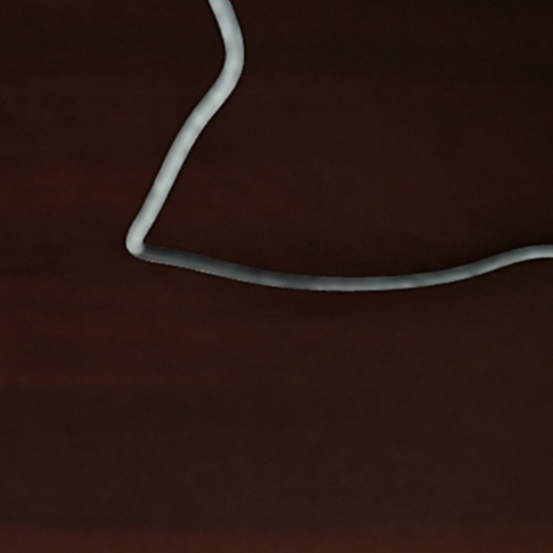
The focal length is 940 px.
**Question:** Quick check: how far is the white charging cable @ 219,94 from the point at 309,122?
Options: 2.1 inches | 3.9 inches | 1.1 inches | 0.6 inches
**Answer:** 3.9 inches

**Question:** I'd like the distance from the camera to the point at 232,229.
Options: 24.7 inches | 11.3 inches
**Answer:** 11.3 inches

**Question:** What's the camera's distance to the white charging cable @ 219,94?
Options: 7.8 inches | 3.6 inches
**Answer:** 7.8 inches

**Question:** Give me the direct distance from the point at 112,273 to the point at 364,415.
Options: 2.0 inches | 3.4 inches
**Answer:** 3.4 inches

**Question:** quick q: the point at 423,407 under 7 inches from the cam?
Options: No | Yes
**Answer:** No

